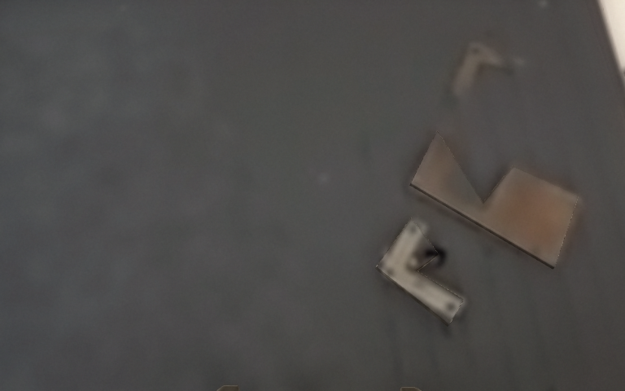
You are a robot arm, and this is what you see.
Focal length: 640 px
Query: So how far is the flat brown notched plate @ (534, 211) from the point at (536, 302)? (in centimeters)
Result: 2.2 cm
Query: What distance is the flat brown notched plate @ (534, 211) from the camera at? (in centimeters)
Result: 15.3 cm
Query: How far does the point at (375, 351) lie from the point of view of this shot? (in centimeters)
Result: 14.3 cm
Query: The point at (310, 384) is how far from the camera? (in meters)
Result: 0.140 m
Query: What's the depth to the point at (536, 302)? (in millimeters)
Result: 147 mm
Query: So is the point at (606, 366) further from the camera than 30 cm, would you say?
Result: no
